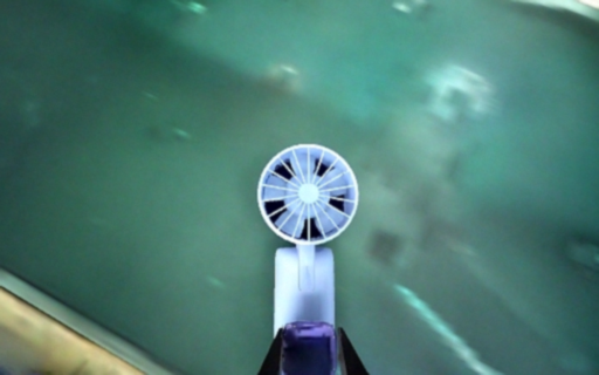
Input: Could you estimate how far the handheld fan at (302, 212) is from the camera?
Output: Roughly 6.2 inches from the viewpoint.
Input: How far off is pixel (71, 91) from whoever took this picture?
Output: About 9.3 inches from the camera.
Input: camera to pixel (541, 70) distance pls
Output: I'd estimate 9.6 inches.
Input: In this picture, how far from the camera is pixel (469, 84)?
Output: It's 9.4 inches away.
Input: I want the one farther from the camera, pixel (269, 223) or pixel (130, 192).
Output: My answer is pixel (130, 192).
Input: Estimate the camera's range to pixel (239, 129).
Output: Depth: 9.1 inches.
